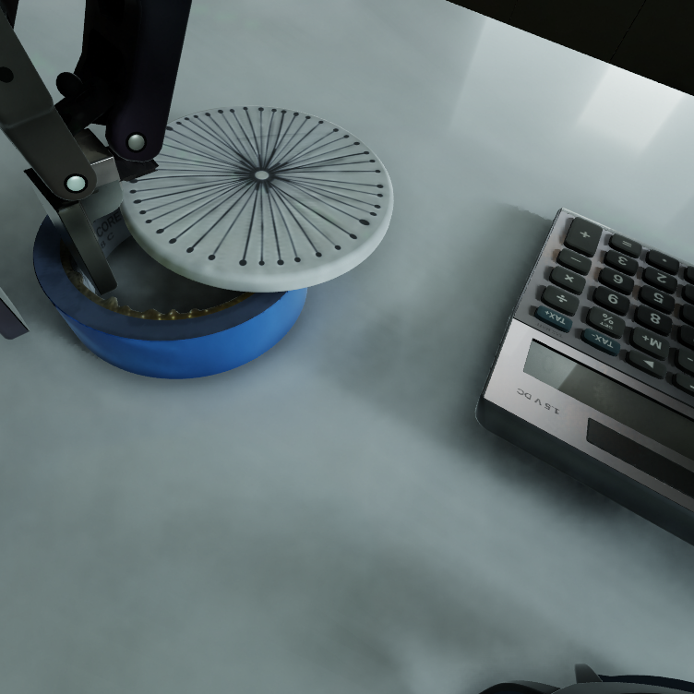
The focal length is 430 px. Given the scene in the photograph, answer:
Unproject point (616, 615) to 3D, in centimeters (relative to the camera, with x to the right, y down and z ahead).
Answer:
(8.0, 8.0, 12.9)

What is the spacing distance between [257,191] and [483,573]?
15.1 cm

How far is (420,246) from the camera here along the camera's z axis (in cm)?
20.5

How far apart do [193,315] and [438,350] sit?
0.09 meters

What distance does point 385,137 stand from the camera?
25.2cm

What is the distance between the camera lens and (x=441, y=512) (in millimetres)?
139

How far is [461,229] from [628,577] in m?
0.16

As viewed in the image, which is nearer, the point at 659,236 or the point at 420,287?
the point at 420,287

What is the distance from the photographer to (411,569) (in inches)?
5.05

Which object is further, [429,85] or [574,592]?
[429,85]

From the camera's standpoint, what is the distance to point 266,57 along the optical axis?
287mm

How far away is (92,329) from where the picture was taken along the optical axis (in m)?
0.13

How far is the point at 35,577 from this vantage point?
0.380 feet

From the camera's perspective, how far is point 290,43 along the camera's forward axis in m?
0.30

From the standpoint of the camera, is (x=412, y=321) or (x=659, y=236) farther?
(x=659, y=236)

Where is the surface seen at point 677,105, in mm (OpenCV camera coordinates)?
(245, -179, 322)

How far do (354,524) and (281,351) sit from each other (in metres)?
0.07
